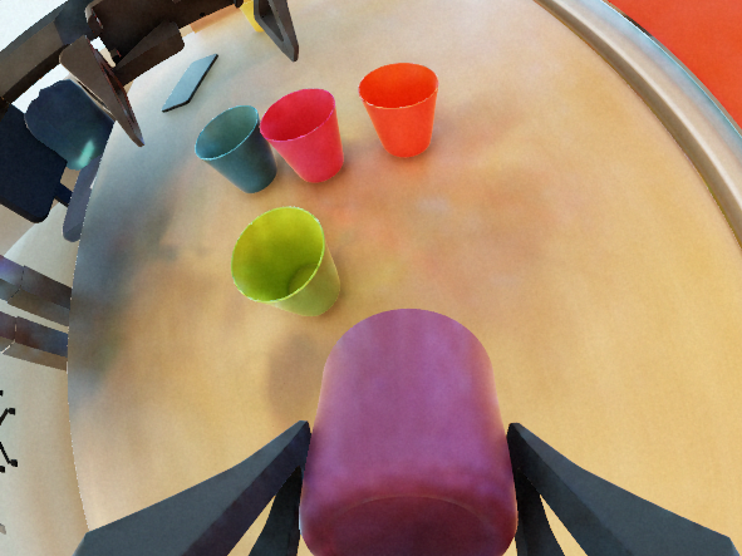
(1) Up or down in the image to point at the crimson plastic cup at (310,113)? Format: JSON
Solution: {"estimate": "up"}
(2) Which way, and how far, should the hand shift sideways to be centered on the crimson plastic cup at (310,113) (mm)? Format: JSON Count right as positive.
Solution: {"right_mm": -104}
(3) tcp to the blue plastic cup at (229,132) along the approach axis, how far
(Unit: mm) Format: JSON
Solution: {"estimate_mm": 287}
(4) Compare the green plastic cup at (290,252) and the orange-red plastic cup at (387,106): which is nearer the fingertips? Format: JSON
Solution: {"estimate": "green plastic cup"}
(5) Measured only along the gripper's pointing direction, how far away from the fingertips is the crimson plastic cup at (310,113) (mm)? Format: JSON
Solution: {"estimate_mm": 288}
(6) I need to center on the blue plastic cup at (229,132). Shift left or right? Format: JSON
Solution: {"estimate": "left"}
